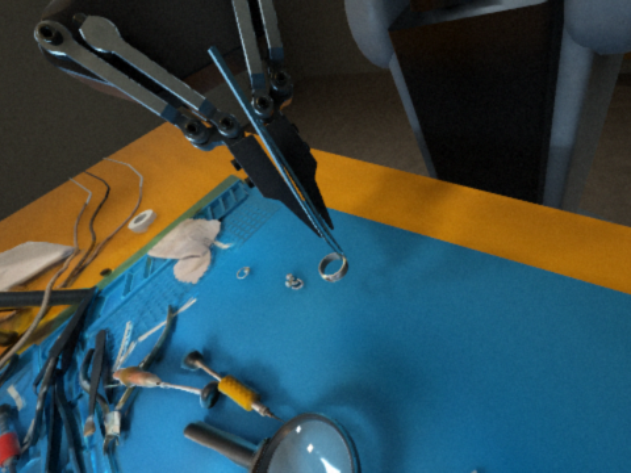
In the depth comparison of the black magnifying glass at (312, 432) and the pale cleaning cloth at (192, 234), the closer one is the black magnifying glass.
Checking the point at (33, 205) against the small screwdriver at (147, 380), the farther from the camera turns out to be the point at (33, 205).
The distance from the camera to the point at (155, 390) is 21 centimeters.
